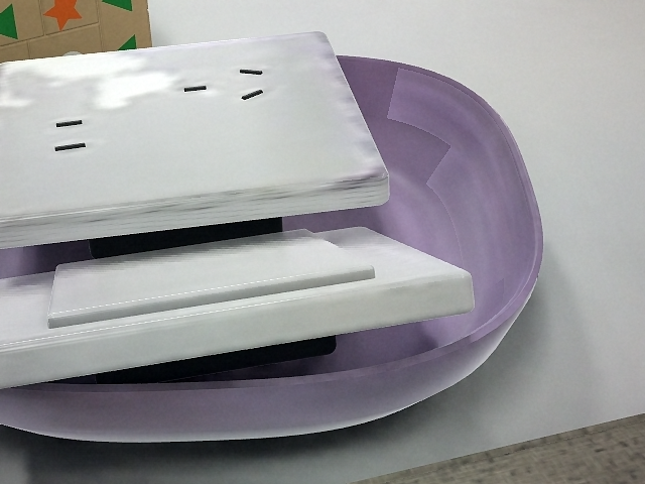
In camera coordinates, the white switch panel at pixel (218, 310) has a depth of 0.205m.
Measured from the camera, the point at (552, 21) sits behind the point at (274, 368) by 0.165m.
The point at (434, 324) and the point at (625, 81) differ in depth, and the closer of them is the point at (434, 324).
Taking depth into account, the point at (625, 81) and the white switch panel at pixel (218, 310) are 0.217m apart.
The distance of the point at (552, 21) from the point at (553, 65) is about 0.036m.
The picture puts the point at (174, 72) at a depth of 0.313m.
